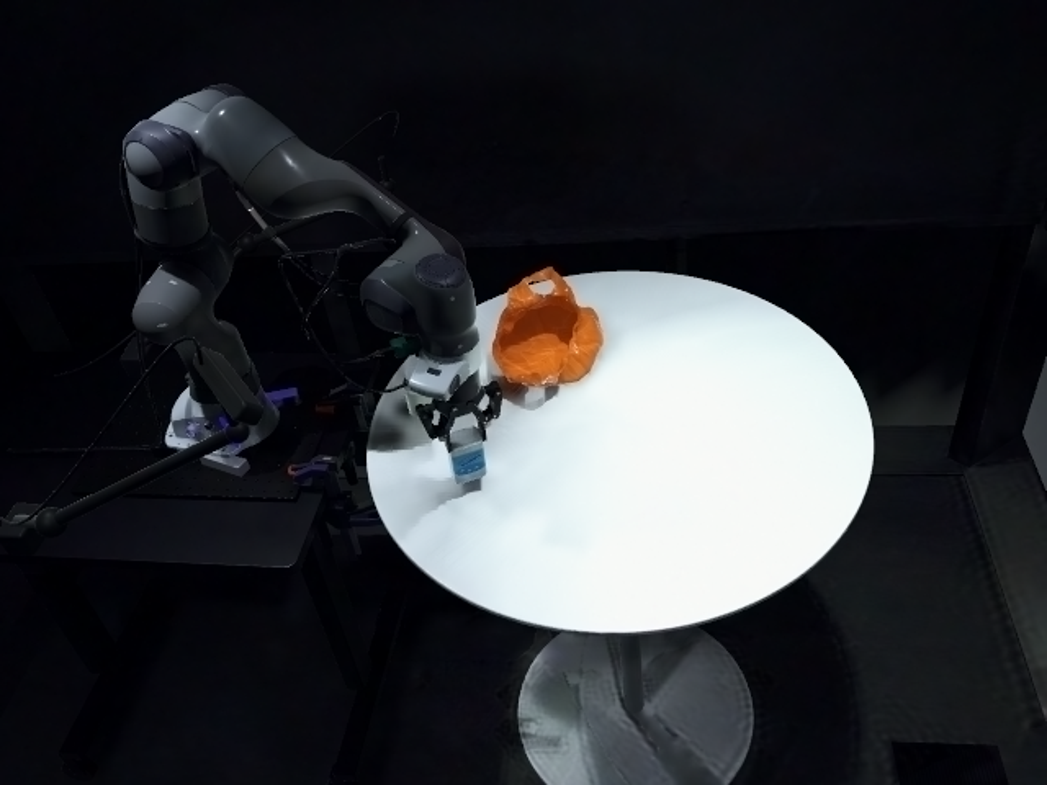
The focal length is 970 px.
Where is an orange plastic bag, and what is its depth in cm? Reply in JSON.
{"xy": [563, 339], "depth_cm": 193.3}
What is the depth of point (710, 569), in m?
1.494
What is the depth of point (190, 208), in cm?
155.6
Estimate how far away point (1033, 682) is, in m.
2.388
